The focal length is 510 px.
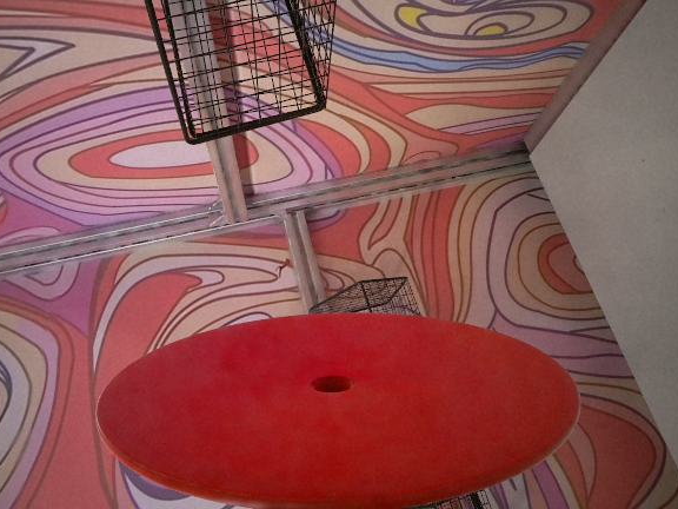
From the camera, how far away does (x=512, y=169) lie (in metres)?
0.842

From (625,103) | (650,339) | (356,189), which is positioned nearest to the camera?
(625,103)

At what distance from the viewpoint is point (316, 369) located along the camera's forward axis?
94mm

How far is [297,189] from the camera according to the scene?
770mm

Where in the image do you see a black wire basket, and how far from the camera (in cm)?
[314,81], 32.3 cm

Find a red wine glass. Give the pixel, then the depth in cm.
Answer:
(237, 389), 8.4 cm

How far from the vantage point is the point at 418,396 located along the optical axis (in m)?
0.079

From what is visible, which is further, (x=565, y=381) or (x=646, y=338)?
(x=646, y=338)

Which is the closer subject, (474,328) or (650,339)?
(474,328)

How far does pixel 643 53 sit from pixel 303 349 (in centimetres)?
58.9

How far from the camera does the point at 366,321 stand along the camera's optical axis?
0.387 feet

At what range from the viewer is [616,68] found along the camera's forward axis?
0.584m

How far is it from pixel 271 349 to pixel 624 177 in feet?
2.029

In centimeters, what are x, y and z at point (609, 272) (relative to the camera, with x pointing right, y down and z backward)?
(34.0, 2.3, -67.0)

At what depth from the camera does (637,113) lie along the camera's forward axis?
0.570m

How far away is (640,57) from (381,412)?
608 millimetres

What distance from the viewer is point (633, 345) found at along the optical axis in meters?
0.656

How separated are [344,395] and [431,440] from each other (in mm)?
22

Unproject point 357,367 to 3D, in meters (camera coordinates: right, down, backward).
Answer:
(0.003, 0.021, -0.095)
